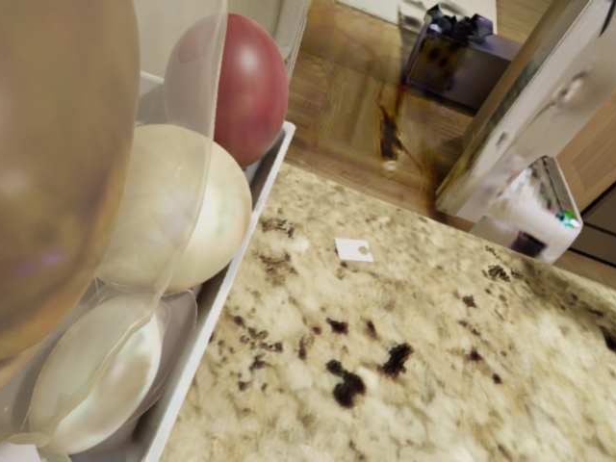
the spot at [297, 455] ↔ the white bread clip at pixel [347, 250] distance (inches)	5.8
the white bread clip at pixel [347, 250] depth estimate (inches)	12.1
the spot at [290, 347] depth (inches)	9.6
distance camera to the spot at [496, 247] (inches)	14.3
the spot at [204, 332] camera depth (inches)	7.8
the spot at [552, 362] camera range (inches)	11.6
